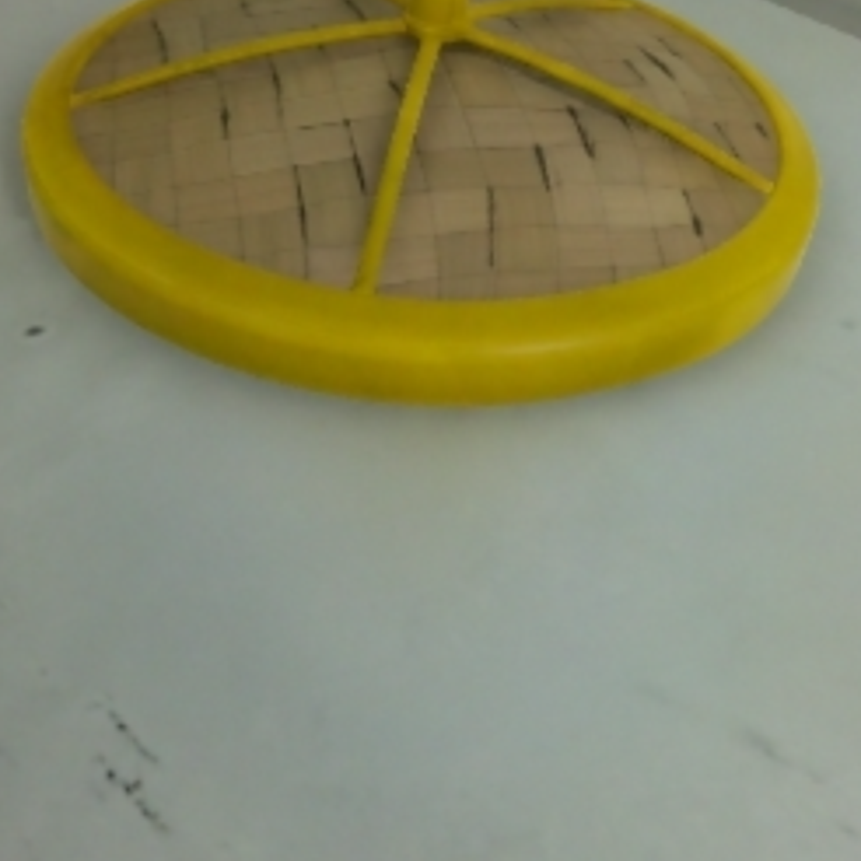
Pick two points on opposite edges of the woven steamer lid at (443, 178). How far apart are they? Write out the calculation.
Real size: about 20.3 cm
Edge pixels: (28, 178), (819, 178)
Size in pixels = 819 - 28 = 791 px
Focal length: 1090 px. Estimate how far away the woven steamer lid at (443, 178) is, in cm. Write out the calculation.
Depth = focal length * real size / size in pixels = 1090 * 20.3 / 791 = 28.0 cm
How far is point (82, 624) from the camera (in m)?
0.197
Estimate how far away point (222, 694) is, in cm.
18.8
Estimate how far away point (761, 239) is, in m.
0.268
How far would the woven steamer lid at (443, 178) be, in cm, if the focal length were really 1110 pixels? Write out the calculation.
Depth = focal length * real size / size in pixels = 1110 * 20.3 / 791 = 28.5 cm
